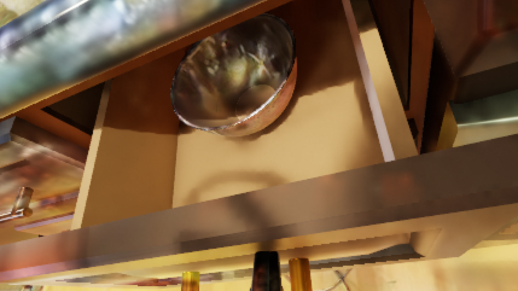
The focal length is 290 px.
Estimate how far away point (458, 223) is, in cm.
10.5
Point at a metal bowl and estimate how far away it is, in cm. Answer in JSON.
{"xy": [232, 102], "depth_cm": 31.3}
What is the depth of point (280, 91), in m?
0.227
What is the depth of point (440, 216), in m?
0.094
